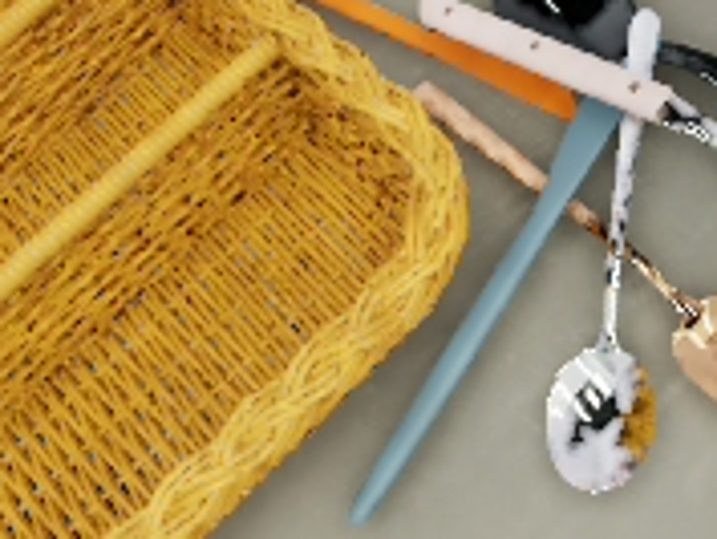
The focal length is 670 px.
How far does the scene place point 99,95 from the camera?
12.34 inches

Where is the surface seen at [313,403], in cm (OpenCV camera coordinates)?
(-0.8, 3.4, 17.4)

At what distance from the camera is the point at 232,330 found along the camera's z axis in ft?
0.837

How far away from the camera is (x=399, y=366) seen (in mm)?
231

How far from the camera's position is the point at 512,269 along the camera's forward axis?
8.27 inches

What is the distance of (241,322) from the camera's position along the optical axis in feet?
0.830

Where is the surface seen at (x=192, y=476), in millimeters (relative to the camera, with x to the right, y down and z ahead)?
(-37, 52, 177)

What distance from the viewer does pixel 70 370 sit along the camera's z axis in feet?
0.897

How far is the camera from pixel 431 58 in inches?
10.65

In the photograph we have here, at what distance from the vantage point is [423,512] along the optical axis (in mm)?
211

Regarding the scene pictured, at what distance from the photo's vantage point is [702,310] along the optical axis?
0.192 m
